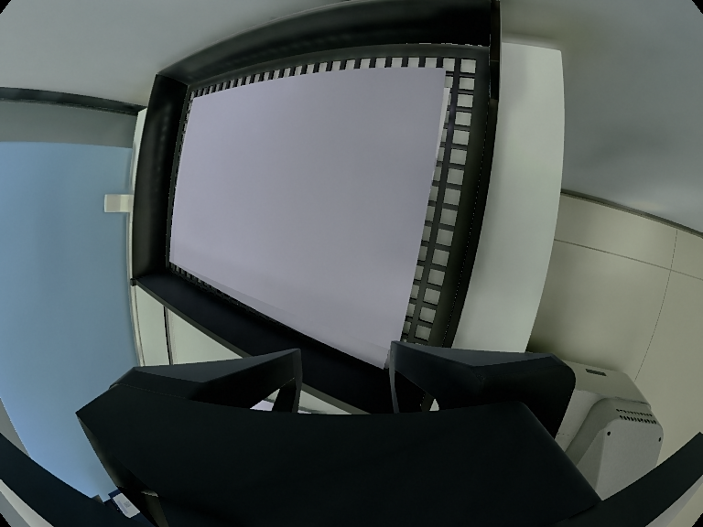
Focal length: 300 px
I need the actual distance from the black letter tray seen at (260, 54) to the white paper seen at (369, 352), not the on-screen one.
~11.4 inches
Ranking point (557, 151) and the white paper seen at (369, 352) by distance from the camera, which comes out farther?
The white paper seen at (369, 352)
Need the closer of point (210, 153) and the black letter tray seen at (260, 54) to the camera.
The black letter tray seen at (260, 54)
